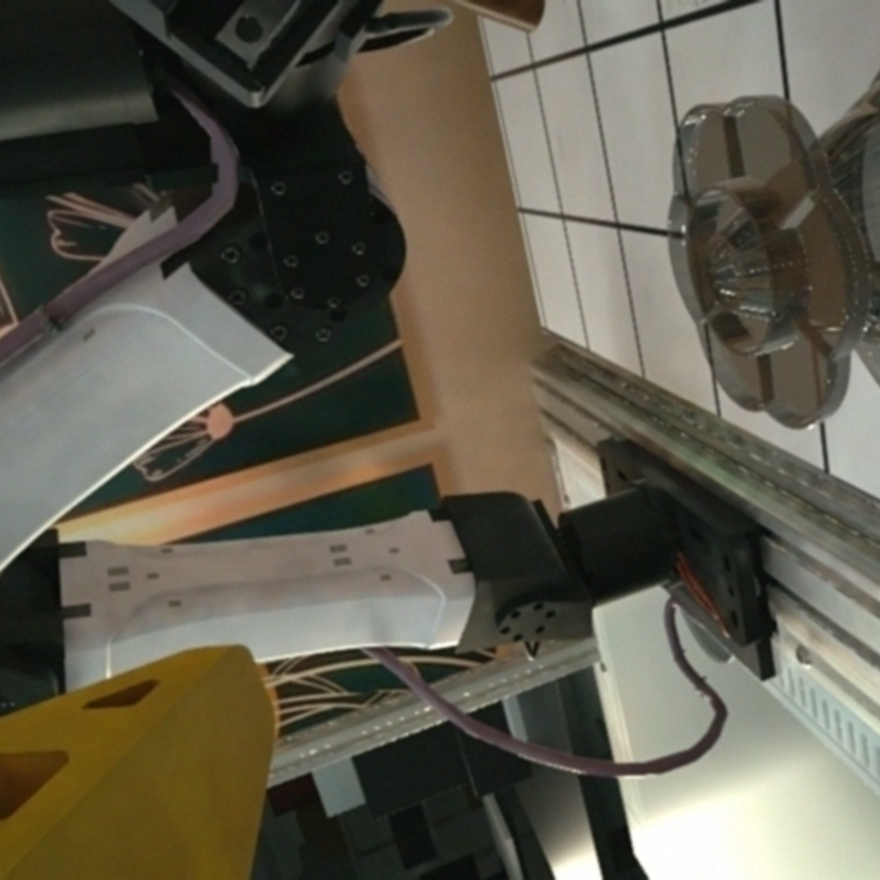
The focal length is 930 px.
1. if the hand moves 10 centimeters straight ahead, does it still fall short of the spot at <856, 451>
yes
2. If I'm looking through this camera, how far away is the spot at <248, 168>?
Its depth is about 30 centimeters.
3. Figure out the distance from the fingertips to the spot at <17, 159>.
I'd put it at 27 centimeters.
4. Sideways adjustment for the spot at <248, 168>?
11 centimeters left, roughly.
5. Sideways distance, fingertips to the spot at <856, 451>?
About 11 centimeters right.
